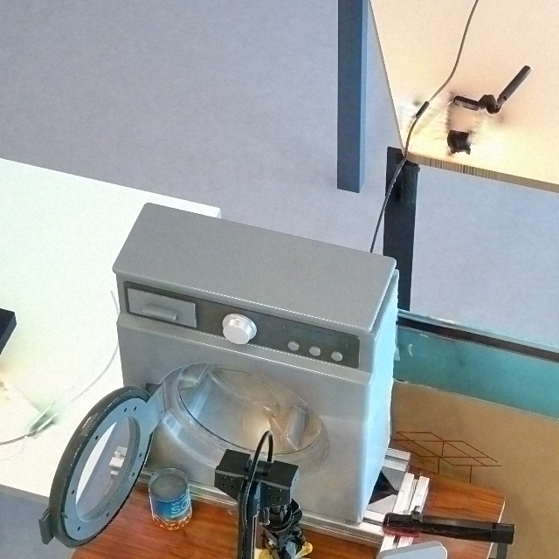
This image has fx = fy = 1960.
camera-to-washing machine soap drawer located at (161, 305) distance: 9.2 ft
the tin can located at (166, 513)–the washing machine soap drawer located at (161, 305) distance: 1.3 ft
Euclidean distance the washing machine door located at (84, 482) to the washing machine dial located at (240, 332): 1.1 ft
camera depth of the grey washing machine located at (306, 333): 9.0 ft
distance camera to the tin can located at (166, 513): 10.0 ft
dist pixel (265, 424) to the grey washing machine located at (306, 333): 1.2 ft
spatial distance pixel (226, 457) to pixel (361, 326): 0.9 ft
